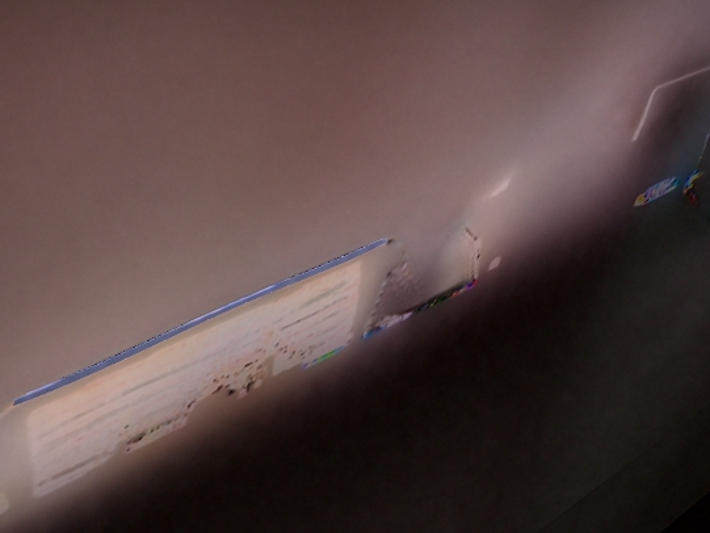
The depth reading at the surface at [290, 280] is 59 centimeters.
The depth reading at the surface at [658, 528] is 154 centimeters.
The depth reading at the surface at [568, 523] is 122 centimeters.
